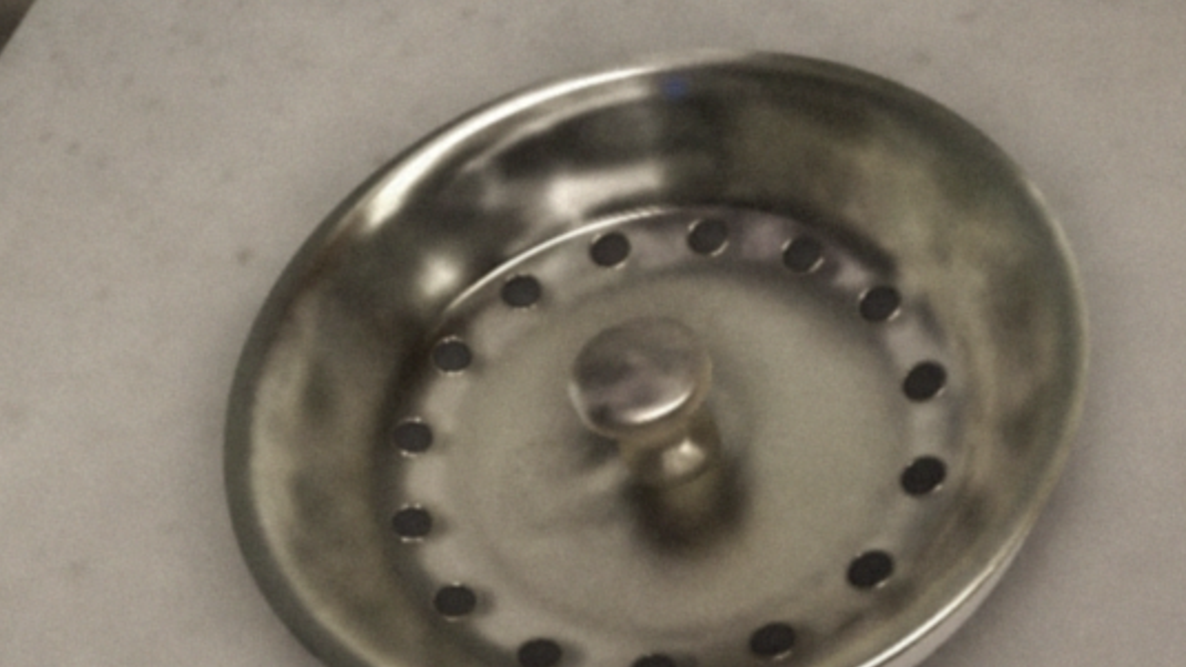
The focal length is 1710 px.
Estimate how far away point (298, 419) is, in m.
0.177
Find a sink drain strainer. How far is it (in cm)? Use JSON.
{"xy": [479, 453], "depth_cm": 18.0}
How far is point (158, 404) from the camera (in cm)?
21.1
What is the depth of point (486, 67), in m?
0.236
